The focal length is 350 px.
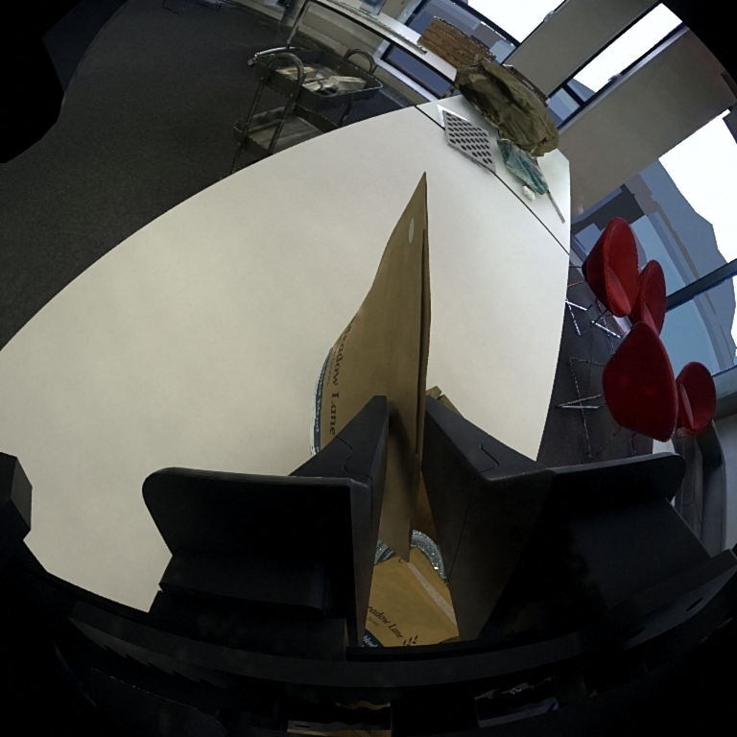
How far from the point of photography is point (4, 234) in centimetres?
78.7

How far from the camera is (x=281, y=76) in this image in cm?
72.8

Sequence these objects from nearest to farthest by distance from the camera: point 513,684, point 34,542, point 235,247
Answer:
point 513,684
point 34,542
point 235,247

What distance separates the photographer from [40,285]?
0.848 m

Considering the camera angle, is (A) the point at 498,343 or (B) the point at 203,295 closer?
(B) the point at 203,295

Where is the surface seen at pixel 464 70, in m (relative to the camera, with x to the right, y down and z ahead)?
(0.404, -1.248, 1.062)

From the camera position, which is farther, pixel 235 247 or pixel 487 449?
pixel 235 247

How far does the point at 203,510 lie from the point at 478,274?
0.748m

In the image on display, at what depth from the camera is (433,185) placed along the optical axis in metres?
0.767

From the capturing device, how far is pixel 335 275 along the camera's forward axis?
522 mm

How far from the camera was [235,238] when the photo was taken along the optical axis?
0.462 meters

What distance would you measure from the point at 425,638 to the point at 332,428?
0.269 m

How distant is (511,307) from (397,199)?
33.9 centimetres

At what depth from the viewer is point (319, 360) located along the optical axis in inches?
18.09

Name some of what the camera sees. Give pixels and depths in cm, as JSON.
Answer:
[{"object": "tub chair", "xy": [640, 365], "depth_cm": 146.4}, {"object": "olive green backpack", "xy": [516, 104], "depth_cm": 102.5}]

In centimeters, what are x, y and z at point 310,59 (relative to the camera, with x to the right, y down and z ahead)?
(-20.7, -110.4, 90.0)

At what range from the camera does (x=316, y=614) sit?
3.7cm

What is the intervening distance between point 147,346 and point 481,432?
0.400 m
